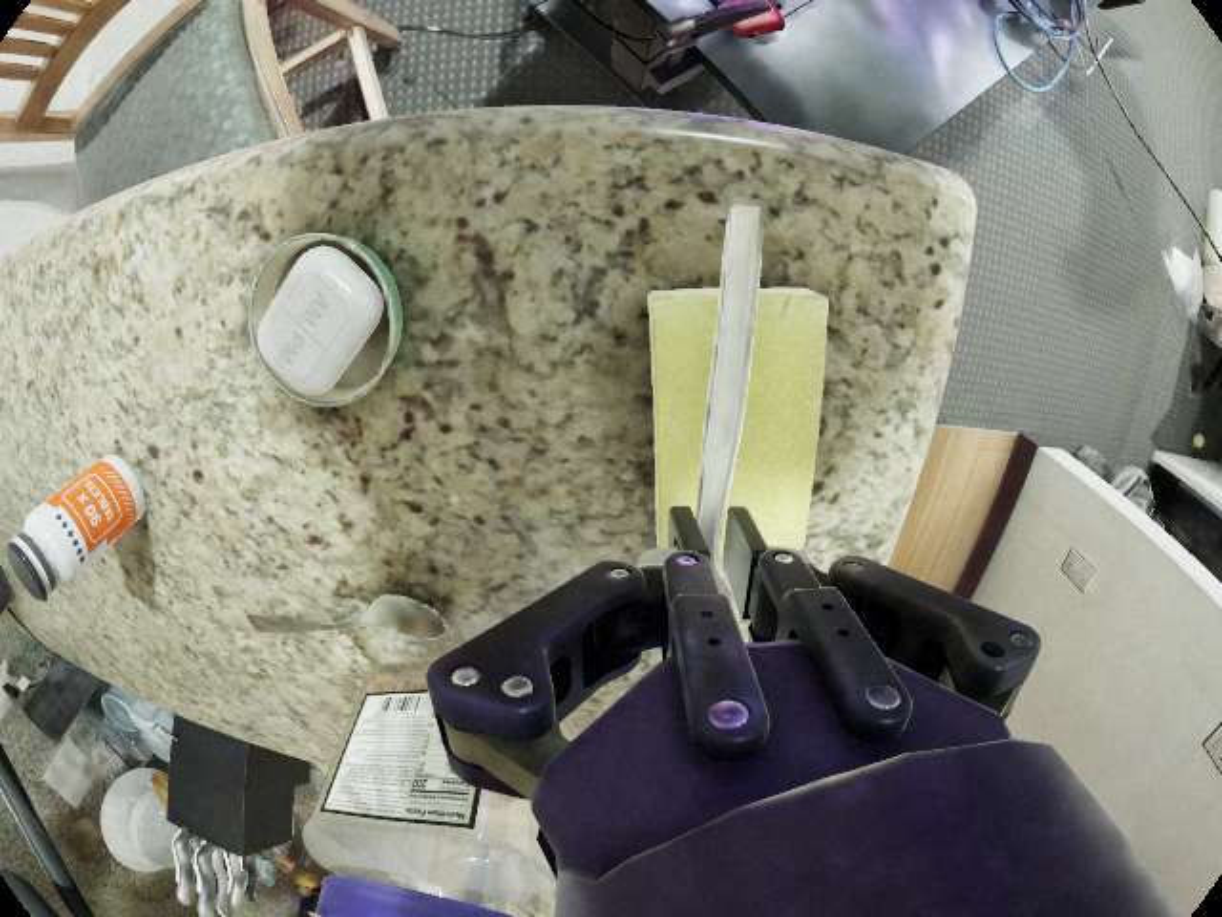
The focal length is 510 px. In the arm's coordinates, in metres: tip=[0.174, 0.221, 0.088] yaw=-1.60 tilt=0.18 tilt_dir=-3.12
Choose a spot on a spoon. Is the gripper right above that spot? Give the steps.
Spoon: at (411, 623)
Going straight down, the gripper lands at: (689, 479)
Offset right in the image ~ -0.147 m
Offset up in the image ~ -0.105 m
Image right, in the arm's axes = (cos(yaw), sin(yaw)) = (cos(-1.60), sin(-1.60)) = (-0.029, -1.000)
Image up, in the arm's axes = (-sin(yaw), cos(yaw)) = (1.000, -0.029)
Move = offset right * image right + offset up * image up = -0.147 * (-0.029, -1.000) + (-0.105) * (1.000, -0.029) = (-0.101, 0.150) m
Target = tip + move = (0.174, 0.221) + (-0.101, 0.150) = (0.073, 0.371) m
Distance to move = sqrt((-0.101)**2 + 0.150**2) = 0.181 m
Lined up (within 0.02 m)? 0.181 >= 0.02, so no
